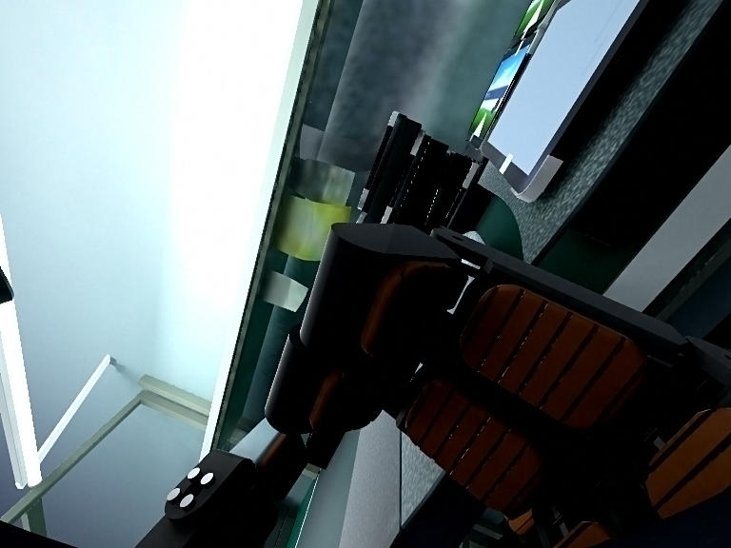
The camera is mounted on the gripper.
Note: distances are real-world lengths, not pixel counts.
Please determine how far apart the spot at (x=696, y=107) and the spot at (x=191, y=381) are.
Roughly 1483 mm
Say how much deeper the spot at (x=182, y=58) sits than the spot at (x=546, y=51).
Roughly 493 mm
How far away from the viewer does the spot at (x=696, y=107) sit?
Roughly 166 mm
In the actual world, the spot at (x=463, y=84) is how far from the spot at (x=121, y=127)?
Roughly 924 mm
